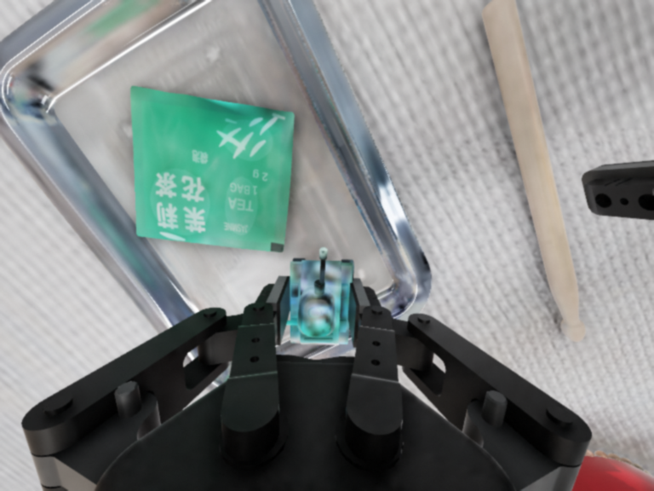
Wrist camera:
Could you tell me how far apart the small teal toy tank at (328,317) and the wooden drumstick at (507,31) really are?
~18.4cm
Point (271,240) closer than 8cm to the lens? Answer yes or no.
No
Quick sanity check: the small teal toy tank at (328,317) more than 20cm out from the camera? Answer yes or no.
No
Compute the depth of the large green packet at (209,172) in camera coordinates.
~16.8cm
Estimate the distance between the camera and point (71,1).
~13.5cm
Find the depth of point (294,137).
~17.0cm
